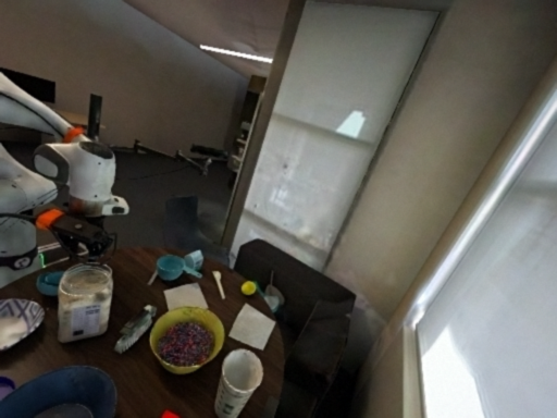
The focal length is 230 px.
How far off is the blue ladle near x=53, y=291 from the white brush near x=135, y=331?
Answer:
0.241 meters
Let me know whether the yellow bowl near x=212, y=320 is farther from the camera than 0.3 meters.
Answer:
yes
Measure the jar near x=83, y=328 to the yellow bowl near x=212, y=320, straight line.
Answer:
0.292 meters
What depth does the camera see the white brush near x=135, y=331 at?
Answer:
0.564 meters
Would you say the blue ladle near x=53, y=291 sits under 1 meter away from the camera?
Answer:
yes
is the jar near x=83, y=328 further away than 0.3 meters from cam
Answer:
yes
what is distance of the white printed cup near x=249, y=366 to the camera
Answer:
0.521 meters
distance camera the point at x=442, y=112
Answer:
1.451 meters
